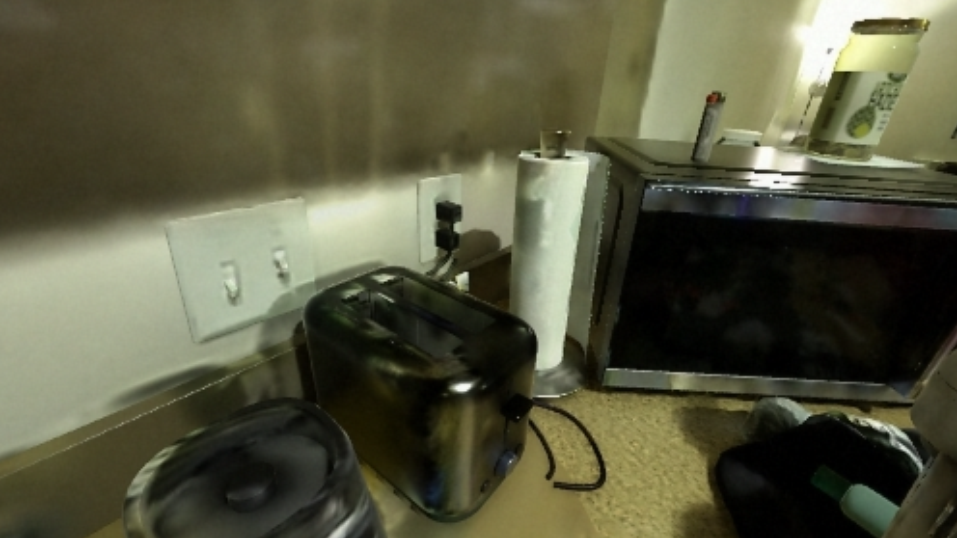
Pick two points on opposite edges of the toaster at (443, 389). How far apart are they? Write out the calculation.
Actual size: about 26.2 cm
Opposite edges: (327, 287), (520, 458)
Size in pixels = sqrt((520 - 327)^2 + (458 - 287)^2) = 258 px
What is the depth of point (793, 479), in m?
0.405
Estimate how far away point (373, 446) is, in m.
0.391
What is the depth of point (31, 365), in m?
0.297
